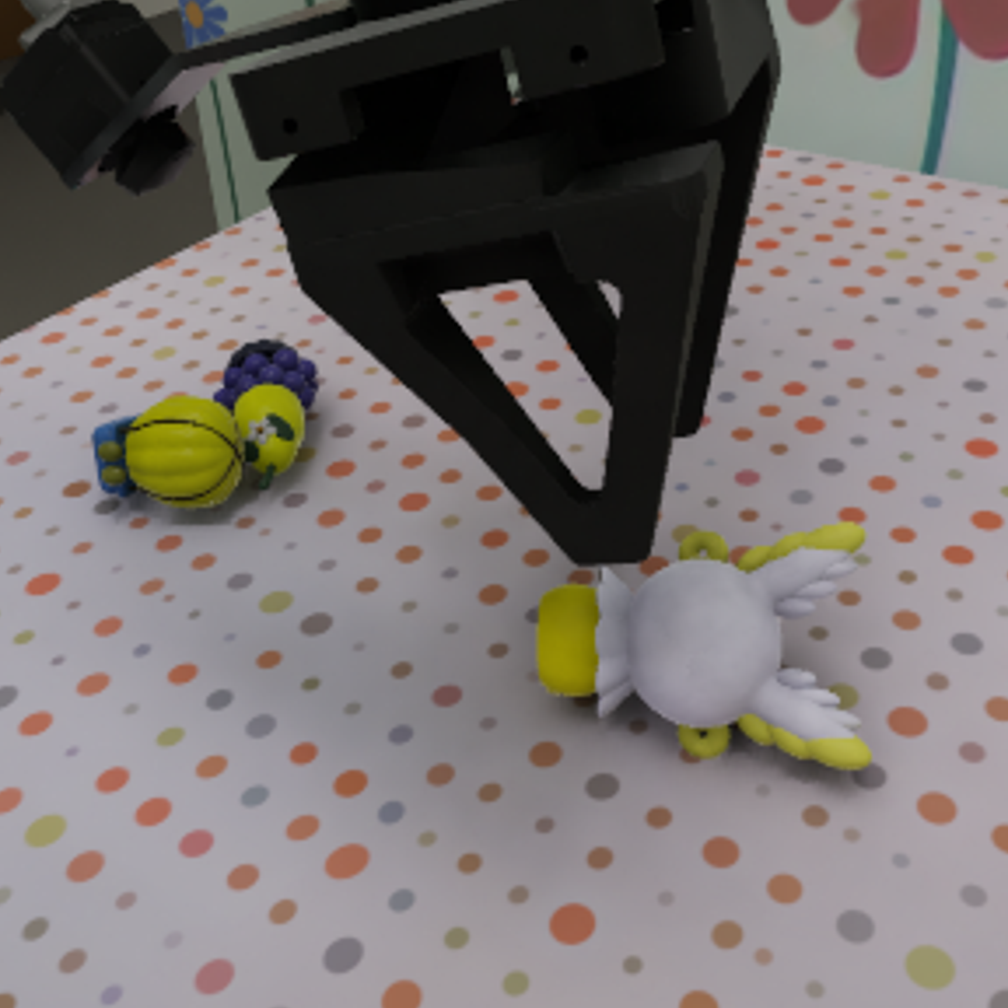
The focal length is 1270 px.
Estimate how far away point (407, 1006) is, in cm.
24.7
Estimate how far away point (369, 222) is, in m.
0.195
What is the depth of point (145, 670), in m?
0.330
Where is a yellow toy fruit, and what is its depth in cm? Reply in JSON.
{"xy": [166, 460], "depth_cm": 37.0}
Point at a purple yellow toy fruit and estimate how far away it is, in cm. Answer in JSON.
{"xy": [264, 390], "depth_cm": 40.0}
